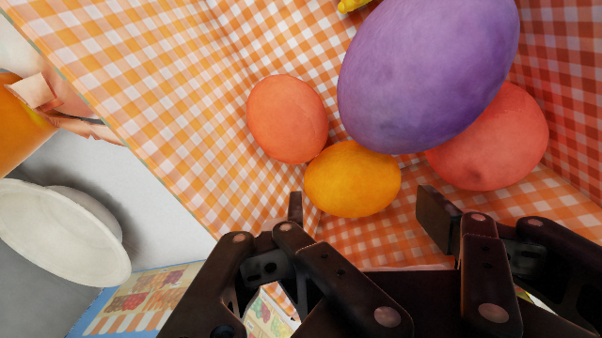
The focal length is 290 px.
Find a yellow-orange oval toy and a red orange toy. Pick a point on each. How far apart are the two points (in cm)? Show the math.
Yellow-orange oval toy: pixel (358, 182), depth ~ 15.8 cm
Red orange toy: pixel (301, 123), depth ~ 14.9 cm
Difference across the image ~ 4.4 cm
Depth difference = 15.8 - 14.9 = 0.9 cm
Distance = sqrt(difference across the image**2 + depth difference**2) = sqrt(4.4**2 + 0.9**2) = 4.5 cm
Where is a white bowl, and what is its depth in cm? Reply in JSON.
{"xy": [61, 234], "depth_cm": 34.2}
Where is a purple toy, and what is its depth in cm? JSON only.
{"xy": [428, 58], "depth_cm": 10.2}
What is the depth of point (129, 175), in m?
0.275
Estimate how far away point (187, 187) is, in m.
0.134
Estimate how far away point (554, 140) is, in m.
0.139
